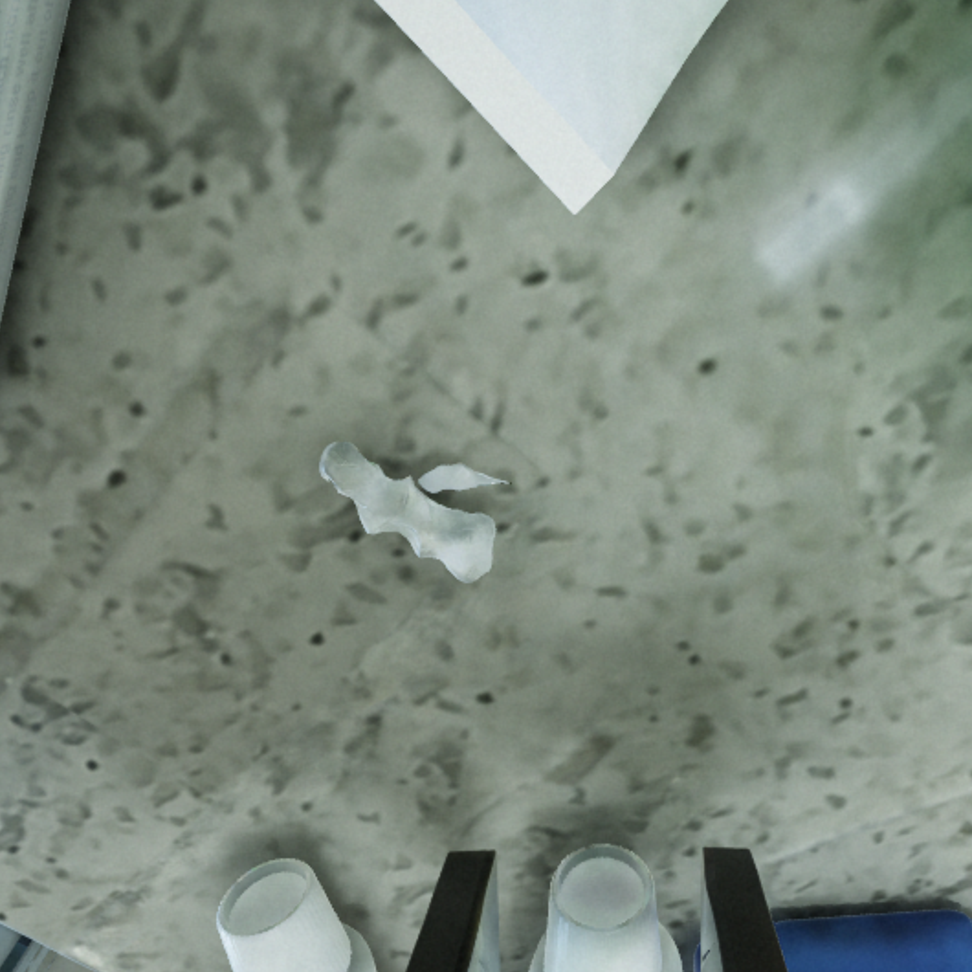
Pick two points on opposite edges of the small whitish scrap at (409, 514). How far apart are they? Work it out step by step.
Actual size ~ 2.5 cm
Edge pixels: (319, 467), (492, 558)
Size in the image = sqrt((492 - 319)**2 + (558 - 467)**2) = 195 px
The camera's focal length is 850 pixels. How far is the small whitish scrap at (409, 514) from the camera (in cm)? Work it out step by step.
Depth = focal length * actual size / size in the image = 850 * 2.5 / 195 = 10.9 cm
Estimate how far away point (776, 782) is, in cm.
13.7
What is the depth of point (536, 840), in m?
0.143
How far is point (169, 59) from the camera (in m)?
0.088
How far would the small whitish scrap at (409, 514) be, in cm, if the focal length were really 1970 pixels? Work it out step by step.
Depth = focal length * actual size / size in the image = 1970 * 2.5 / 195 = 25.3 cm
